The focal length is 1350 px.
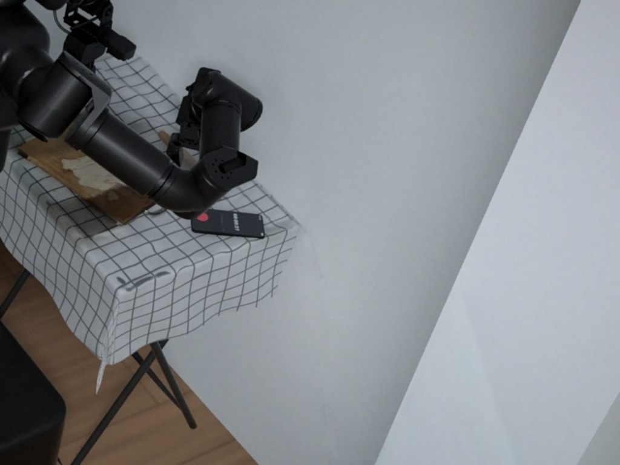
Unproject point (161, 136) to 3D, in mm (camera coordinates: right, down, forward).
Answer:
(-334, -216, 3026)

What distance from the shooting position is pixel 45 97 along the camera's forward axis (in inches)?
89.35

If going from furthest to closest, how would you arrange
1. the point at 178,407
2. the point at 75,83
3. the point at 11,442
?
1. the point at 178,407
2. the point at 11,442
3. the point at 75,83

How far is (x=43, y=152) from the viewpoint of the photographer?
2888mm

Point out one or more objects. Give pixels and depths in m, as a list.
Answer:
- black smartphone [254, 221]: 2.897 m

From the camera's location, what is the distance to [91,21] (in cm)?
289.2

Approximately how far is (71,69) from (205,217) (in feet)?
2.221

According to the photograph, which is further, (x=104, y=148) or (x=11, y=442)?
(x=11, y=442)

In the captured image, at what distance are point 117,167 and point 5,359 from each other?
860 mm

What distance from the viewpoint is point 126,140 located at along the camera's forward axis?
2.318m

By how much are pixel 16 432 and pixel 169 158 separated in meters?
0.837

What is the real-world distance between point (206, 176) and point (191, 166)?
2.021ft

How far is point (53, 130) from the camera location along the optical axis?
7.512 feet

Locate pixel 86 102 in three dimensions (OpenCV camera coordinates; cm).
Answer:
(-38.2, -22.3, 230.2)

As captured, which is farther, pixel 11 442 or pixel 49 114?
pixel 11 442

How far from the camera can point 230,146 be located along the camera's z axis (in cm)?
249.3

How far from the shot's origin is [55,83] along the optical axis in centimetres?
226.6

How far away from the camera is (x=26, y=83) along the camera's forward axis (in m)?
2.291
